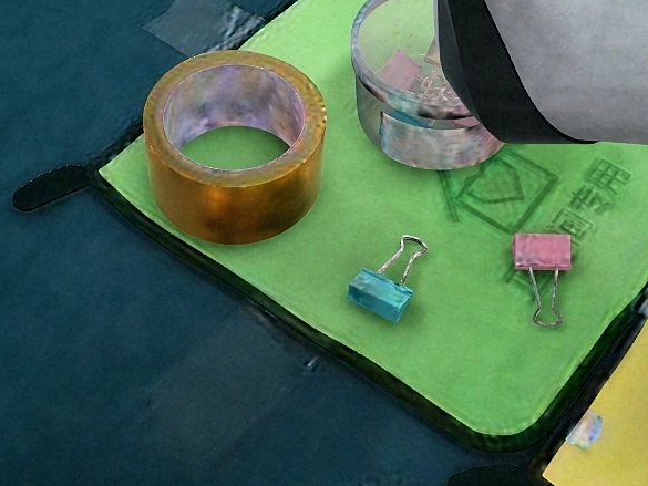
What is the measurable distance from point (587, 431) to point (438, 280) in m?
0.117

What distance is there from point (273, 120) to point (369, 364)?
0.168 m

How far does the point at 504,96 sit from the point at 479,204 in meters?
0.330

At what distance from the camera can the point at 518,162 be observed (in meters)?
0.754

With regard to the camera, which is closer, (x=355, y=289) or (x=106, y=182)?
(x=355, y=289)

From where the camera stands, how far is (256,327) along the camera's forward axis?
2.251 ft

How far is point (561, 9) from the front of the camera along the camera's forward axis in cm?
38.3

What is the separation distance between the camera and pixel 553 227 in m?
0.727

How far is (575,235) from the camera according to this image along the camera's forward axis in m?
0.724

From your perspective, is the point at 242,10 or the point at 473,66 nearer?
the point at 473,66

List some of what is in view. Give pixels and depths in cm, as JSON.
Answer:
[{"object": "pink binder clip", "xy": [526, 254], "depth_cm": 70.4}, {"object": "teal binder clip", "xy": [377, 299], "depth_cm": 67.9}]

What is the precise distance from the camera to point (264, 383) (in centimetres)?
66.6

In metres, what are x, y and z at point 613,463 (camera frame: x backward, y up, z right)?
(-0.642, -0.112, 0.147)

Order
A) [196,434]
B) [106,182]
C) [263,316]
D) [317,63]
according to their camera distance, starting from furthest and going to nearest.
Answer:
1. [317,63]
2. [106,182]
3. [263,316]
4. [196,434]

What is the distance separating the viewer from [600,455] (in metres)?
0.644

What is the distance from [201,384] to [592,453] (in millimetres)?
205

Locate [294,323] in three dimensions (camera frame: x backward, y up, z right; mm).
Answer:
(-684, -44, -16)

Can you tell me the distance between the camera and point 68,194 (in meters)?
0.732
